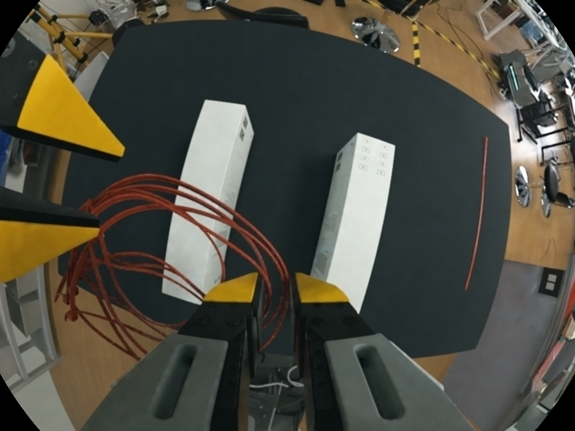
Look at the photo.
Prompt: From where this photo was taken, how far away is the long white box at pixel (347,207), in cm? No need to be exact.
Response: 29 cm

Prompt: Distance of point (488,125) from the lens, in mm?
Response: 426 mm

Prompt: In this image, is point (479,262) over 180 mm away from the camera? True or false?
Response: True

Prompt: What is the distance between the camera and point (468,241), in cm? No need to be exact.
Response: 42 cm

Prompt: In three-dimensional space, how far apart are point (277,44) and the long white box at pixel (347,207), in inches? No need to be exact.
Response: 15 in

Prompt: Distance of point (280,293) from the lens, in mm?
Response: 393 mm

